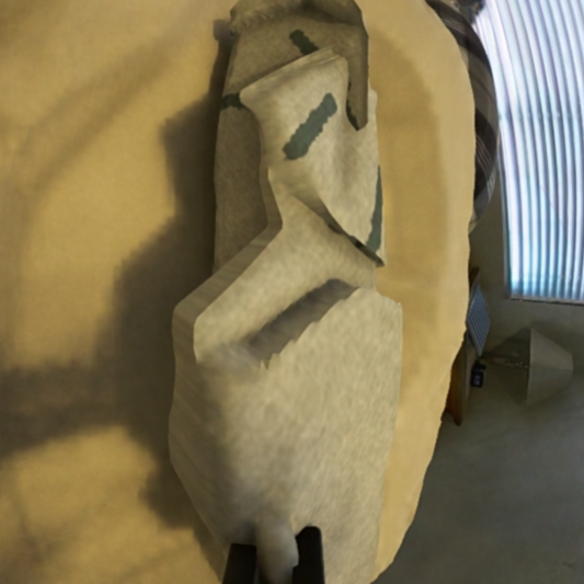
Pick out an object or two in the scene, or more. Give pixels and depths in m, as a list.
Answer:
- towel (250, 378): 0.070 m

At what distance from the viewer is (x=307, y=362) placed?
0.252 feet

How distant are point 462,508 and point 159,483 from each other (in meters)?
1.512

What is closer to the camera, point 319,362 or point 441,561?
point 319,362

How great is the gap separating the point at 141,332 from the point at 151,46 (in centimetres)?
11.8

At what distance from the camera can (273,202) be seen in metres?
0.091

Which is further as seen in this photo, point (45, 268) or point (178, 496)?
point (178, 496)

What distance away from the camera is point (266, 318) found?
0.276ft

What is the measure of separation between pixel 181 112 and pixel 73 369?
115 mm

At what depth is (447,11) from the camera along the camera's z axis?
595mm

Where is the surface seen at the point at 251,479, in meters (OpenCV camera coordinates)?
(-0.008, 0.038, 0.065)

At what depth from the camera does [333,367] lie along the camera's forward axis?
82 millimetres

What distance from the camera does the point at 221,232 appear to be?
13.6 cm

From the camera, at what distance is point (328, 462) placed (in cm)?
7.8

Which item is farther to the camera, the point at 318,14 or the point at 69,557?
the point at 69,557

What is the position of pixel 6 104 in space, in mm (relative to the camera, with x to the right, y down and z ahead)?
(-91, -60, 77)

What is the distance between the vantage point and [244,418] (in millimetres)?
68

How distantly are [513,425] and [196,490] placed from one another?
1862mm
